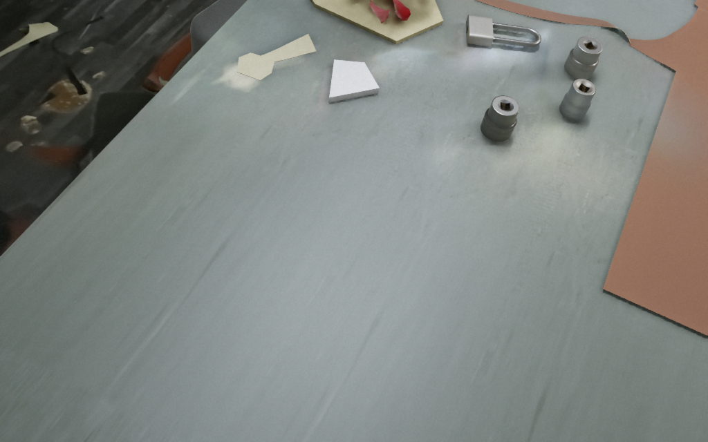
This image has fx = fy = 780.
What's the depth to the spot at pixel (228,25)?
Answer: 103.4 centimetres.
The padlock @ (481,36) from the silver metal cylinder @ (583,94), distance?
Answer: 17.1 centimetres.
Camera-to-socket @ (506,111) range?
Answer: 93.9 centimetres.
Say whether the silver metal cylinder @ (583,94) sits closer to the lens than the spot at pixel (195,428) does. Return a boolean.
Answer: False
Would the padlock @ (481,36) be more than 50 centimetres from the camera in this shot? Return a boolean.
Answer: True
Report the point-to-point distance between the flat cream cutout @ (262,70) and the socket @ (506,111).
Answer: 31.2 centimetres.
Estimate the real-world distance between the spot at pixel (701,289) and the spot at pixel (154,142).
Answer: 64.7 centimetres.
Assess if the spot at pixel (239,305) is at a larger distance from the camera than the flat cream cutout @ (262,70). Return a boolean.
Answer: False
